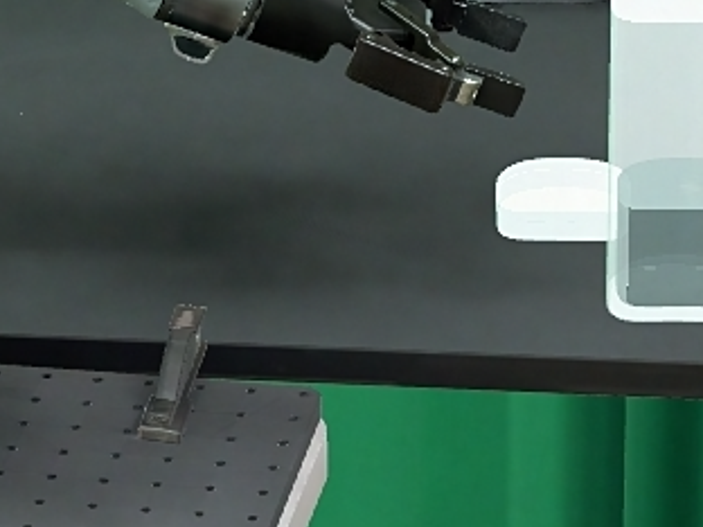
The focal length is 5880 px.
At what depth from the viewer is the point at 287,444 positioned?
3.305m

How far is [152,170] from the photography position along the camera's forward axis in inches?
144.18

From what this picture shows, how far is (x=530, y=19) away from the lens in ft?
12.705

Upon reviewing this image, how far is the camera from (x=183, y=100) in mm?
3758

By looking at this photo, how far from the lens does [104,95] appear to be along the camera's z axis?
12.353 feet

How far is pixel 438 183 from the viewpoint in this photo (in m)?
3.641

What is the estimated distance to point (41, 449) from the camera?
3.304m

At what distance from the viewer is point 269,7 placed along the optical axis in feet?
11.226

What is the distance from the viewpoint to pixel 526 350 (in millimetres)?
3432
